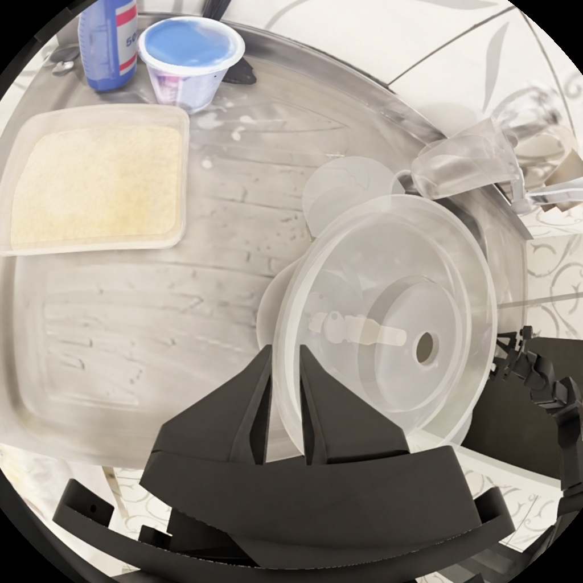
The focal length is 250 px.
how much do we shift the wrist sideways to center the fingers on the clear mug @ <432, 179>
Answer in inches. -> Right by 9.6 in.
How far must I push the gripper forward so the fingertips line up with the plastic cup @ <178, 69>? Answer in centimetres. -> 11.9 cm.
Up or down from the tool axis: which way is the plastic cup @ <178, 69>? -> Up.
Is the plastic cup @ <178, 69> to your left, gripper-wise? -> Yes.
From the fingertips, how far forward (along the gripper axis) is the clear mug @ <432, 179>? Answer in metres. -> 0.303 m.
